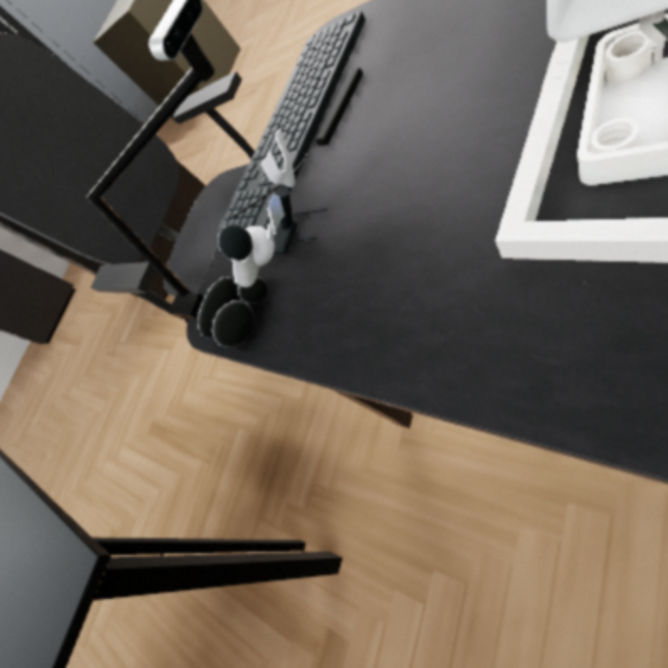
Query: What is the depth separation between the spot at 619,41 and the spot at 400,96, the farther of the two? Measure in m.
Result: 0.189
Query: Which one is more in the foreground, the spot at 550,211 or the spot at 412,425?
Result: spot at 550,211
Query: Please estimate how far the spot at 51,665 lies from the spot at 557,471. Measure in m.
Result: 0.996
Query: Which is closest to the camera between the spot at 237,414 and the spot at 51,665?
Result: spot at 51,665
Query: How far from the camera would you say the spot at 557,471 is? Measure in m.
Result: 0.936
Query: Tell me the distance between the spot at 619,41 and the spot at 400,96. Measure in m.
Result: 0.263
